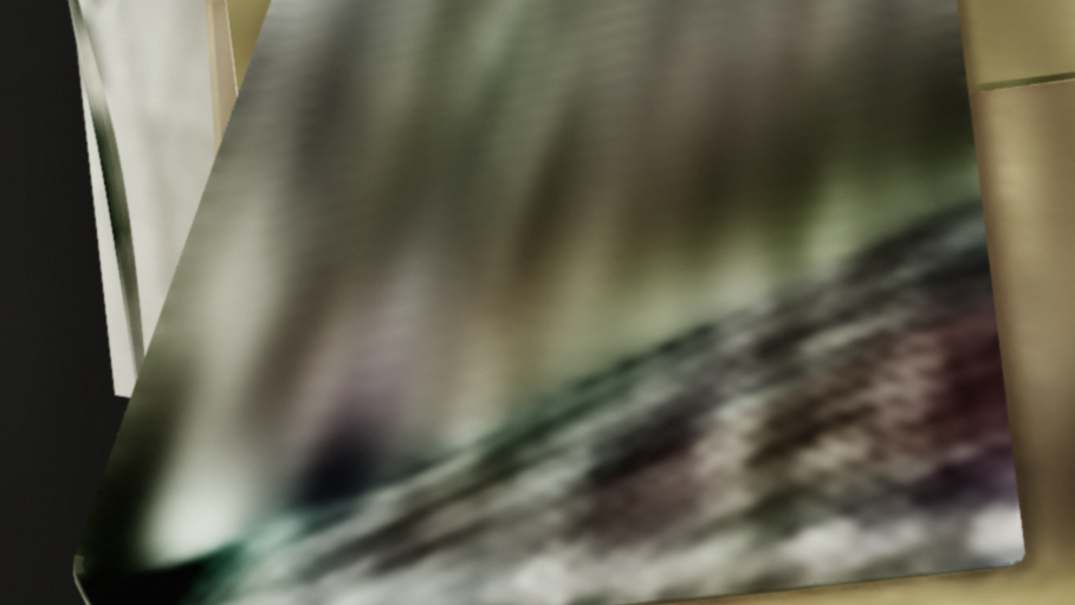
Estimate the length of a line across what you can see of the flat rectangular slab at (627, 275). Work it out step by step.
Actual size ≈ 26.1 cm
Opposite edges: (155, 327), (986, 237)
Apparent size = √((986 − 155)² + (327 − 237)²) = 836 px
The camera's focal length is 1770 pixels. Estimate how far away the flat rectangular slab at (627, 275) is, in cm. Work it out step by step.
Depth = focal length × actual size / apparent size = 1770 × 26.1 / 836 = 55.3 cm
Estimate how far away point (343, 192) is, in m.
0.594
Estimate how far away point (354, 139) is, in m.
0.621
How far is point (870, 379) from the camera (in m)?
0.506
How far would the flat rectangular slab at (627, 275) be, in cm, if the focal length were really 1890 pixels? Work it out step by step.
Depth = focal length × actual size / apparent size = 1890 × 26.1 / 836 = 59.0 cm
